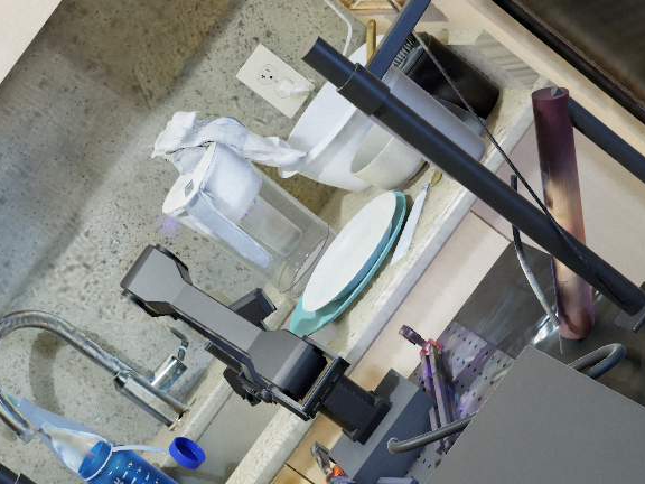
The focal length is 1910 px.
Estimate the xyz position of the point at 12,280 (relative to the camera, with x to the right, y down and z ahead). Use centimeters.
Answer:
(-52.1, 6.5, 321.7)

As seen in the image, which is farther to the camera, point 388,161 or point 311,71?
point 311,71

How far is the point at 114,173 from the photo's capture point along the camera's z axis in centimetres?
323.9

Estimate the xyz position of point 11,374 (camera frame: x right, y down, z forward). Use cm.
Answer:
(-52.5, 22.4, 323.2)

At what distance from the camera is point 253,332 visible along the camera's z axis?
2.444 m

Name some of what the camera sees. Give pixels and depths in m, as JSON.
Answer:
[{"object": "white plate", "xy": [360, 232], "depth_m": 2.973}, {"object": "white towel", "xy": [181, 135], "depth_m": 3.018}, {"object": "water filter pitcher", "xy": [255, 232], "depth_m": 3.028}]

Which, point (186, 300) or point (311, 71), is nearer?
point (186, 300)

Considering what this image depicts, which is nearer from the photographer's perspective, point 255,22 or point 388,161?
point 388,161

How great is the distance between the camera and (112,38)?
10.554 ft

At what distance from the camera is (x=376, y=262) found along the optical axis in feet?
9.131

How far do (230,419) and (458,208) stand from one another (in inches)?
26.41

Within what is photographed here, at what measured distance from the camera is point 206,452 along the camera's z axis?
3.184m

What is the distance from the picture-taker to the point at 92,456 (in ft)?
10.236

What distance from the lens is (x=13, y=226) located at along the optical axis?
10.529ft

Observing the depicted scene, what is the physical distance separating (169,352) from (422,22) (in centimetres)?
74.8

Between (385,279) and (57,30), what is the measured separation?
0.802m

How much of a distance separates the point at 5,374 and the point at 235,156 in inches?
22.41

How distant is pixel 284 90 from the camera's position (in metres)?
3.265
